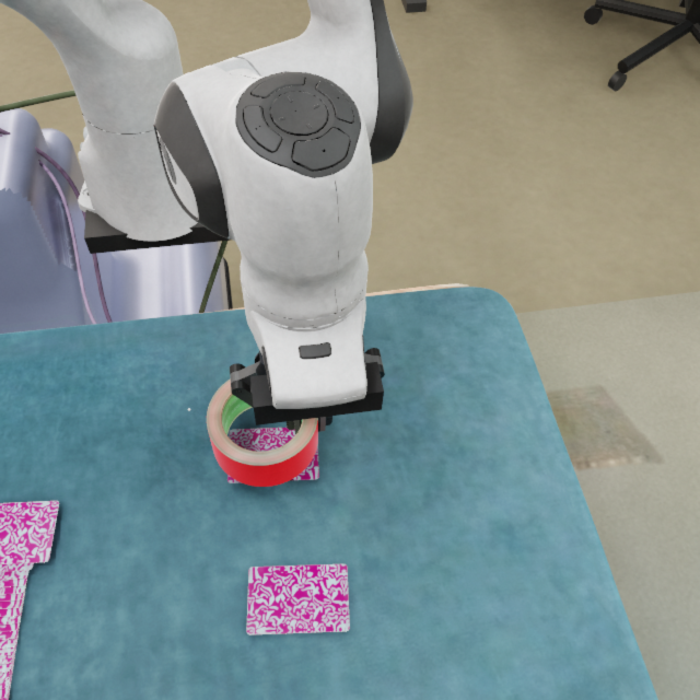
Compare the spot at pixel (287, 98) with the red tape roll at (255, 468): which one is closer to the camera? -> the spot at pixel (287, 98)
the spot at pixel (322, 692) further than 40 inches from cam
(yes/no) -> no
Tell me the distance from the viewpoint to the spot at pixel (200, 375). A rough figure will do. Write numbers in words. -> thirty inches
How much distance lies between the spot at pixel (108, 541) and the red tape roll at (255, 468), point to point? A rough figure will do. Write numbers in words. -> six inches
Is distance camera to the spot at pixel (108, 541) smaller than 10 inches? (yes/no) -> no
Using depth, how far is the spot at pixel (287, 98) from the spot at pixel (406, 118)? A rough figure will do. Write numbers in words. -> five inches
